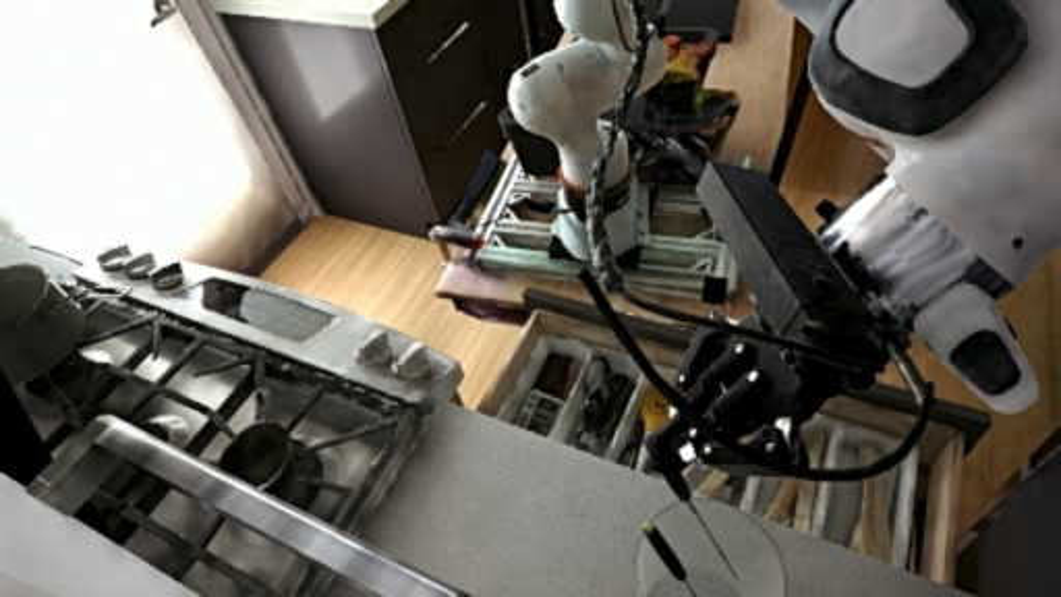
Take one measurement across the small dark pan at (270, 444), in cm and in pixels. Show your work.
Physical size ≈ 7.2 cm
Edges: (243, 429), (292, 453)
Size in pixels = √((292 − 243)² + (453 − 429)²) = 55 px
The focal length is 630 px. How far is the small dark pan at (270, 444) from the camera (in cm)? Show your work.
Depth = focal length × physical size / size in pixels = 630 × 7.2 / 55 = 82.5 cm
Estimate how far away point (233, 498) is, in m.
0.212
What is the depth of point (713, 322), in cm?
22.9
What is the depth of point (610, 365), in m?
1.042
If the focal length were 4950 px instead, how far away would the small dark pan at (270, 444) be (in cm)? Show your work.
Depth = focal length × physical size / size in pixels = 4950 × 7.2 / 55 = 648.0 cm
